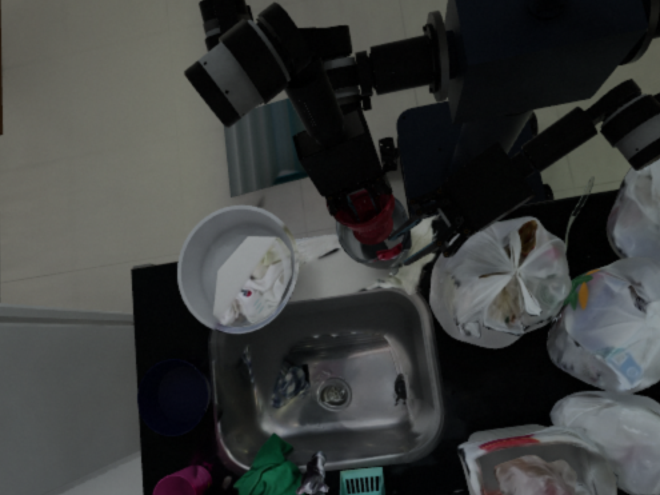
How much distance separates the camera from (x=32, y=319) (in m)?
1.393

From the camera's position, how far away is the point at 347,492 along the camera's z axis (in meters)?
0.840

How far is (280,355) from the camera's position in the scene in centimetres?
117.2

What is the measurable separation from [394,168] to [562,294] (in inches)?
45.70

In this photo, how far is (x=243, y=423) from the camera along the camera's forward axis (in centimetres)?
103.6

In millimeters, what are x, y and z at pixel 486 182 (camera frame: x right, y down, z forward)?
(229, -95, 629)

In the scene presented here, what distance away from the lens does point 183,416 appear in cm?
95.9

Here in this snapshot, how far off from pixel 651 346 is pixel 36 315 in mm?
1653

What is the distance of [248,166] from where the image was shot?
2.029 metres

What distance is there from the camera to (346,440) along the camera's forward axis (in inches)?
39.62

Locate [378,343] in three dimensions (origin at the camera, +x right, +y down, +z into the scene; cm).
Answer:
(13.0, 26.0, 113.6)

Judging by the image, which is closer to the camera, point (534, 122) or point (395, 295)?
point (395, 295)

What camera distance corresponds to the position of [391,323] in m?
1.138

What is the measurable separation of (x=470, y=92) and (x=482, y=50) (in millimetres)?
99

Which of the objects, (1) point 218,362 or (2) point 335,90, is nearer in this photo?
(2) point 335,90

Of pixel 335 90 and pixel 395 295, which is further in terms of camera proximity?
pixel 395 295

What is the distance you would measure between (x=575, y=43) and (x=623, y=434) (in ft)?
2.266
